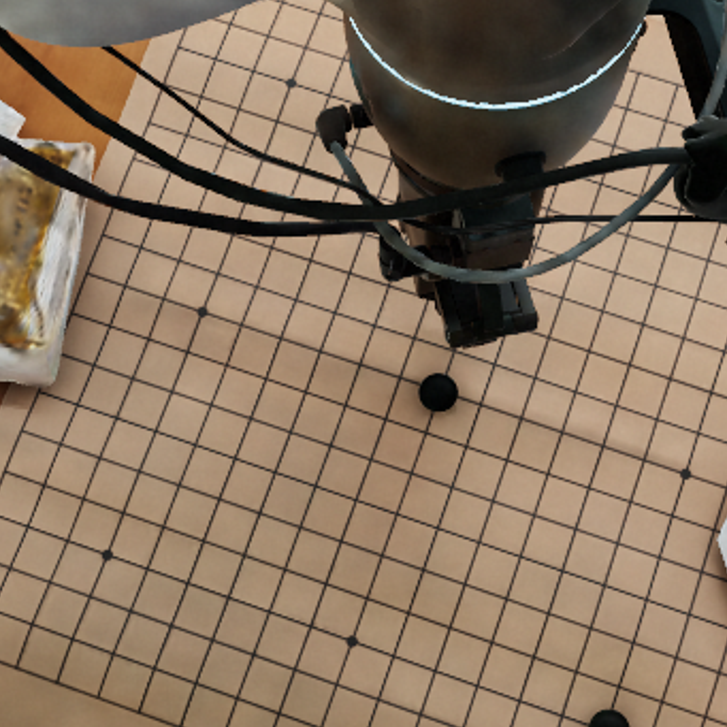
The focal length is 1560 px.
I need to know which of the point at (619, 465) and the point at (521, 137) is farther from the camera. point at (619, 465)
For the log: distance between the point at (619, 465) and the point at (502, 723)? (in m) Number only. 0.149
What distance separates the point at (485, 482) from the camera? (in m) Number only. 0.823
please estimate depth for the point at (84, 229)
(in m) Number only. 0.860
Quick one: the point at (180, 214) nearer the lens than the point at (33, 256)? Yes
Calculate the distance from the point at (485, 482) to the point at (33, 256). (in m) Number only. 0.271
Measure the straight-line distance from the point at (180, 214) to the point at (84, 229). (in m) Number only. 0.320
